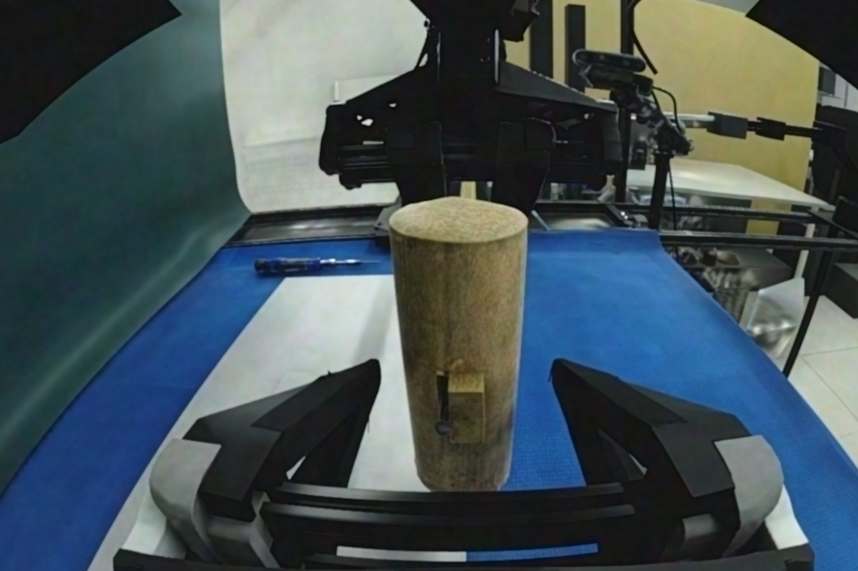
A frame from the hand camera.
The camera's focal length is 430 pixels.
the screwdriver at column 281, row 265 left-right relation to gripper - left
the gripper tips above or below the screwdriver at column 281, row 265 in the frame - below
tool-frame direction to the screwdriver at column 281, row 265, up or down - down
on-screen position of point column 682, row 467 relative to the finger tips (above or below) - below
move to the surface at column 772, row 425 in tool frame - 242 mm right / 113 mm down / 66 mm forward
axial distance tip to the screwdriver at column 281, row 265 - 364 mm
